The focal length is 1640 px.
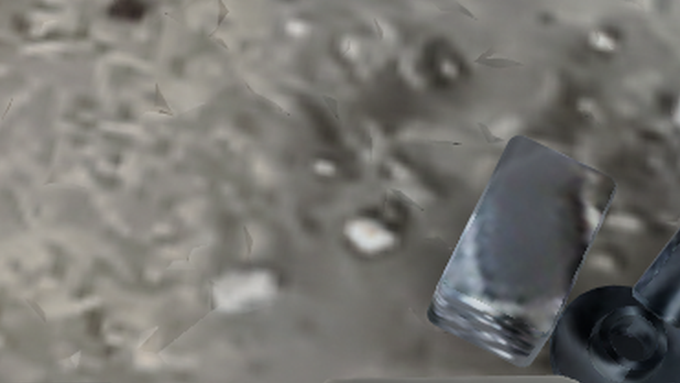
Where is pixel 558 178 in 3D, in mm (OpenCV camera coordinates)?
(51, -3, 393)

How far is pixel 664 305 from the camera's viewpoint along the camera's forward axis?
38.9 cm

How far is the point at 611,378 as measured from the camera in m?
0.40

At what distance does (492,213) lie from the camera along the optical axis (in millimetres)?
388

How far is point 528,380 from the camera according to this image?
0.376ft

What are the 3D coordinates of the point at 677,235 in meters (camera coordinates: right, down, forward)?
(0.079, 0.010, 0.393)

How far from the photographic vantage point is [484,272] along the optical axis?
38.2 centimetres

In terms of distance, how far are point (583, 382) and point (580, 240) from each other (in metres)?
0.04

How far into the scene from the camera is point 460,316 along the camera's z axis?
1.280ft

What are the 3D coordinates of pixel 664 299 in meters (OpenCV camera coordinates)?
(0.075, 0.025, 0.389)

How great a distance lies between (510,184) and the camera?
39.1 centimetres

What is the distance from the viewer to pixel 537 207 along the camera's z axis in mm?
389

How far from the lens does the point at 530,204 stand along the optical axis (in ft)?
1.28
